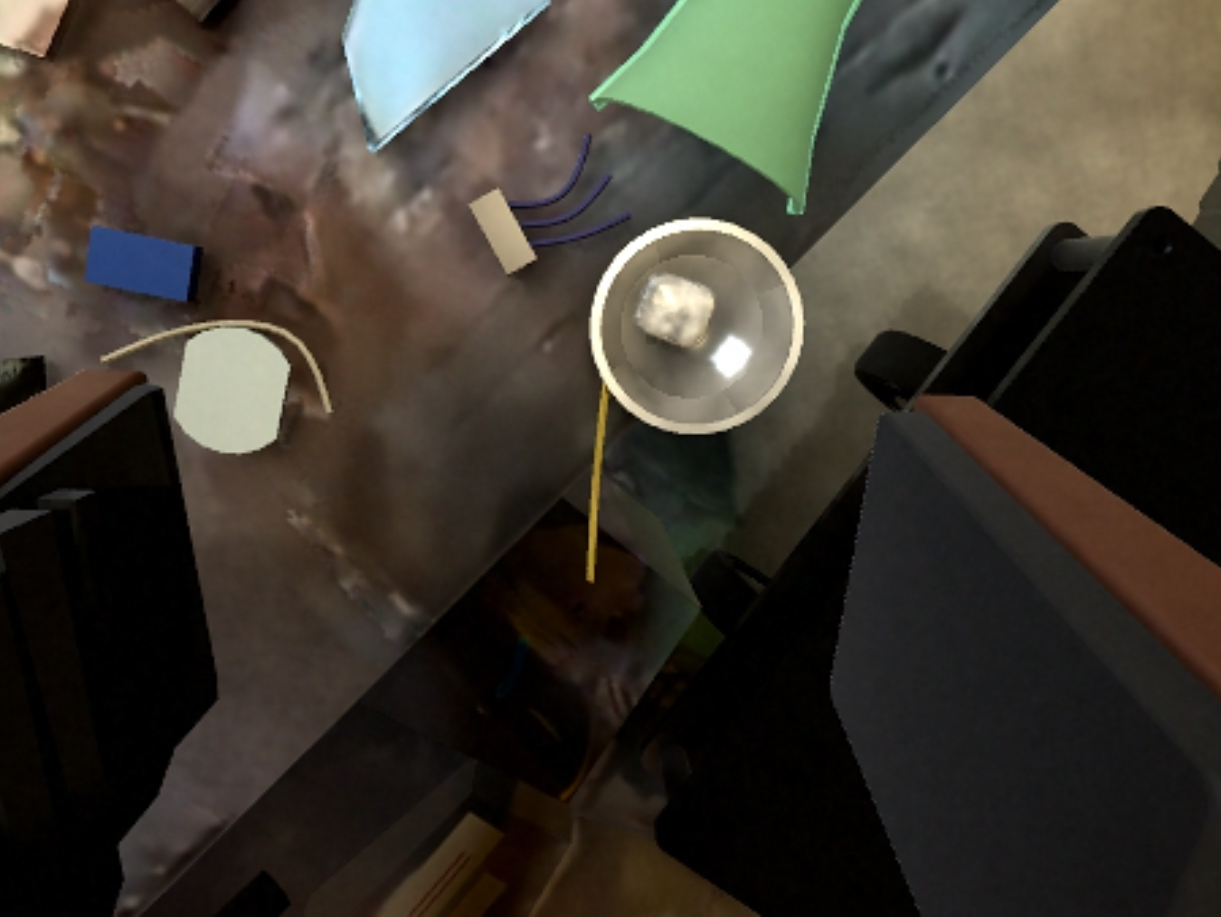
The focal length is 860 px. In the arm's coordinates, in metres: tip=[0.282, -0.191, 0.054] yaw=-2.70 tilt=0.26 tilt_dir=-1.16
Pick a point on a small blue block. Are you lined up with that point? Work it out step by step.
Small blue block: pixel (120, 269)
Spot straight below the gripper: (549, 404)
Offset right in the picture ≈ -0.077 m
Offset up in the picture ≈ 0.022 m
Picture right, in the arm's axes = (cos(yaw), sin(yaw)) = (cos(-2.70), sin(-2.70)) = (-0.904, -0.427)
Picture up, in the arm's axes = (-sin(yaw), cos(yaw)) = (0.427, -0.904)
Move = offset right * picture right + offset up * picture up = -0.077 * (-0.904, -0.427) + 0.022 * (0.427, -0.904) = (0.079, 0.013) m
New position = tip + move = (0.282, -0.191) + (0.079, 0.013) = (0.361, -0.178) m
Distance to move = sqrt(0.079^2 + 0.013^2) = 0.080 m
Lined up (within 0.02 m)? 0.080 >= 0.02, so no
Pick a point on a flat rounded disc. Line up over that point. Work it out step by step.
Flat rounded disc: pixel (215, 413)
Spot straight below the gripper: (549, 404)
Offset right in the picture ≈ -0.063 m
Offset up in the picture ≈ -0.004 m
Picture right, in the arm's axes = (cos(yaw), sin(yaw)) = (cos(-2.70), sin(-2.70)) = (-0.904, -0.427)
Picture up, in the arm's axes = (-sin(yaw), cos(yaw)) = (0.427, -0.904)
Move = offset right * picture right + offset up * picture up = -0.063 * (-0.904, -0.427) + (-0.004) * (0.427, -0.904) = (0.055, 0.031) m
New position = tip + move = (0.282, -0.191) + (0.055, 0.031) = (0.337, -0.160) m
Distance to move = sqrt(0.055^2 + 0.031^2) = 0.063 m
Lined up to begin with (within 0.02 m)? 0.063 >= 0.02, so no
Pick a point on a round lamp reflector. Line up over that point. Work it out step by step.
Round lamp reflector: pixel (693, 329)
Spot straight below the gripper: (549, 404)
Offset right in the picture ≈ 0.025 m
Offset up in the picture ≈ 0.015 m
Picture right, in the arm's axes = (cos(yaw), sin(yaw)) = (cos(-2.70), sin(-2.70)) = (-0.904, -0.427)
Picture up, in the arm's axes = (-sin(yaw), cos(yaw)) = (0.427, -0.904)
Move = offset right * picture right + offset up * picture up = 0.025 * (-0.904, -0.427) + 0.015 * (0.427, -0.904) = (-0.016, -0.024) m
New position = tip + move = (0.282, -0.191) + (-0.016, -0.024) = (0.266, -0.215) m
Distance to move = sqrt((-0.016)^2 + (-0.024)^2) = 0.029 m
Lined up to begin with (within 0.02 m)? 0.029 >= 0.02, so no
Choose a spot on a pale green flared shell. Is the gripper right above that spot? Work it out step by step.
Pale green flared shell: pixel (723, 77)
Spot straight below the gripper: (549, 404)
Offset right in the picture ≈ 0.027 m
Offset up in the picture ≈ 0.057 m
Picture right, in the arm's axes = (cos(yaw), sin(yaw)) = (cos(-2.70), sin(-2.70)) = (-0.904, -0.427)
Picture up, in the arm's axes = (-sin(yaw), cos(yaw)) = (0.427, -0.904)
Move = offset right * picture right + offset up * picture up = 0.027 * (-0.904, -0.427) + 0.057 * (0.427, -0.904) = (0.000, -0.063) m
New position = tip + move = (0.282, -0.191) + (0.000, -0.063) = (0.282, -0.254) m
Distance to move = sqrt(0.000^2 + (-0.063)^2) = 0.063 m
Lined up (within 0.02 m)? 0.063 >= 0.02, so no
